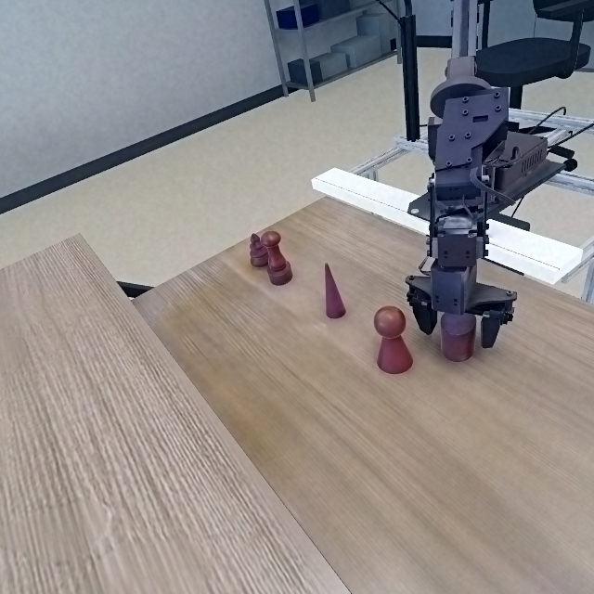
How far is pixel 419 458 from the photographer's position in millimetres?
400

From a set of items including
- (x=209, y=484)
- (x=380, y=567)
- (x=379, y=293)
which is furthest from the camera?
(x=379, y=293)

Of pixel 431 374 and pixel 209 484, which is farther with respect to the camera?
pixel 431 374

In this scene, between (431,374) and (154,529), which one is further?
(431,374)

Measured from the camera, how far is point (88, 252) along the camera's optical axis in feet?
1.83

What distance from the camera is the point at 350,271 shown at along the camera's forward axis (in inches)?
24.95

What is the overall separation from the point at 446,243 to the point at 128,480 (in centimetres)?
29.0

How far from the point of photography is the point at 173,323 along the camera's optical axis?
62.4 centimetres

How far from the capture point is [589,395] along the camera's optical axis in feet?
1.36

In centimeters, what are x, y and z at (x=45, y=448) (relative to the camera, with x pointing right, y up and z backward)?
(-18.1, -10.9, -32.8)

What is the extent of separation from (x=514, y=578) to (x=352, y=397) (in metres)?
0.20

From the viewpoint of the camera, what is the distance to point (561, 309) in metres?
0.50

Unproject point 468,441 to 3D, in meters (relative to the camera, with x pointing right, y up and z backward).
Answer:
(0.151, -0.127, -0.403)

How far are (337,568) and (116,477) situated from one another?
0.18m

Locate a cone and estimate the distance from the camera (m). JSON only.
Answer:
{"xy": [331, 290], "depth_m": 0.543}

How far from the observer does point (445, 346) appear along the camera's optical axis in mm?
472

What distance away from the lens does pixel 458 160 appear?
0.36 metres

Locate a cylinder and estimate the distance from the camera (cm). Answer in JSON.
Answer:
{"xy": [461, 338], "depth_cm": 45.2}

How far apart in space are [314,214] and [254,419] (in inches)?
16.34
